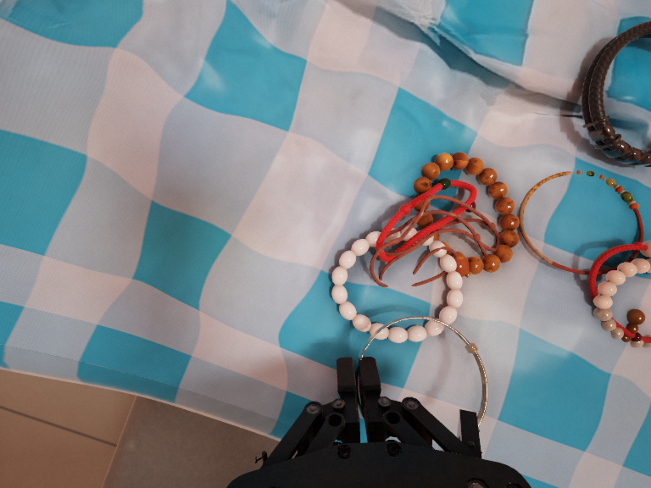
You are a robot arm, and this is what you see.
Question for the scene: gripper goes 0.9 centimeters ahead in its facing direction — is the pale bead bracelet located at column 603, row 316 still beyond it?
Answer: Yes.
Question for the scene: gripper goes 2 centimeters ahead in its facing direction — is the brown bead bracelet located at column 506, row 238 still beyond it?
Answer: Yes.
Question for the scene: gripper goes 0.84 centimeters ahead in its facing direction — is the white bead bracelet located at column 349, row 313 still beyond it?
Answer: Yes.
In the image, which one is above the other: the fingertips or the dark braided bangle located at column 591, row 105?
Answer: In the image, the dark braided bangle located at column 591, row 105 is above the fingertips.
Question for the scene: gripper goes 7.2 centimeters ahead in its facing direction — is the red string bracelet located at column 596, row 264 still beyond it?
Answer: No.
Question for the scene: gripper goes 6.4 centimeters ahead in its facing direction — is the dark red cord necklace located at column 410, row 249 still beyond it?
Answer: No.
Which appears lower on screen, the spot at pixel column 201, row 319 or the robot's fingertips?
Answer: In the 2D image, the robot's fingertips appear lower than the spot at pixel column 201, row 319.
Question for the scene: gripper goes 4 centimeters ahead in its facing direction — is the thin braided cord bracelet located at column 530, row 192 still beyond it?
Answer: Yes.
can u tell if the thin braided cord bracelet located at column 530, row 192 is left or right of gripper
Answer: Right for the thin braided cord bracelet located at column 530, row 192.
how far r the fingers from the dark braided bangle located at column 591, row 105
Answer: Looks like 18.9 centimeters.
